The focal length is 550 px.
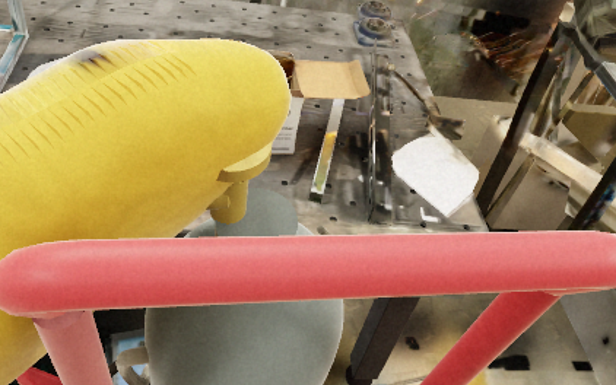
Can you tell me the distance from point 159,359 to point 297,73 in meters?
0.845

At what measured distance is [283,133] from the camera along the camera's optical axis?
4.072ft

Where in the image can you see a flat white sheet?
(437, 174)

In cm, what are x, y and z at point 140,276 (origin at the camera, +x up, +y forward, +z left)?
(-3.7, 24.3, 7.4)

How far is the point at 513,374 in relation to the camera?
6.297 ft

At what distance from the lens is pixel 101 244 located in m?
0.247

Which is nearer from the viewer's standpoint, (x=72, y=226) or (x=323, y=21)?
(x=72, y=226)

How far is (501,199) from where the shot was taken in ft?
6.969

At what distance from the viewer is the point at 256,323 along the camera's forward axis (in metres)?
0.467

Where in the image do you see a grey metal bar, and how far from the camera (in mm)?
(329, 140), 1305 mm

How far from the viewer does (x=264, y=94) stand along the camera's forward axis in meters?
0.361

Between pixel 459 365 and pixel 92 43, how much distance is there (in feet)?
4.426

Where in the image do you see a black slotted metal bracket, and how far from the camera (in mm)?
(380, 212), 1203 mm

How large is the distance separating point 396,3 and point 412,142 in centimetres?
149.7

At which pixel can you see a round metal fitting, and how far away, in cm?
(365, 28), 171.2 cm

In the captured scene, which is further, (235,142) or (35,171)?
(235,142)

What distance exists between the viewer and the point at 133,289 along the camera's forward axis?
24.3 centimetres

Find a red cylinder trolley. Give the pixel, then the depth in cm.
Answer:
(73, 343), 33.0 cm

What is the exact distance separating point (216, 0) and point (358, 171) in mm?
865

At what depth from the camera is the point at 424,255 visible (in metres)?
0.275

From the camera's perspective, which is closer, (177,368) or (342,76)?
(177,368)

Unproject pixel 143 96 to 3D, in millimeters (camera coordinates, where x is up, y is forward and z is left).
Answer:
(55, 308, 94)
